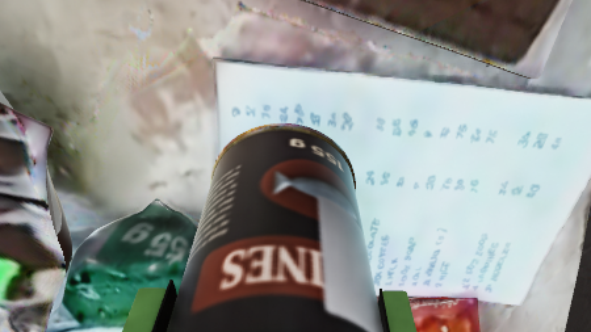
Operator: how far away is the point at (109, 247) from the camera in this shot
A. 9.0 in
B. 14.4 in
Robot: A
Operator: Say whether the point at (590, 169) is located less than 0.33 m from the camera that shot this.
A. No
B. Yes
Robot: B
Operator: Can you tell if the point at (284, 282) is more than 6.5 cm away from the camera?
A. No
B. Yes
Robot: B
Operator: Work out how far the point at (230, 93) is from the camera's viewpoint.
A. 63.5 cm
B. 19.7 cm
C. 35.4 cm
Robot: B
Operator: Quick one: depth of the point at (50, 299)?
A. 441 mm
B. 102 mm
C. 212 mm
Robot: C
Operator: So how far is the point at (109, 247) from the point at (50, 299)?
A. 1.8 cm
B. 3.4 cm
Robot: B
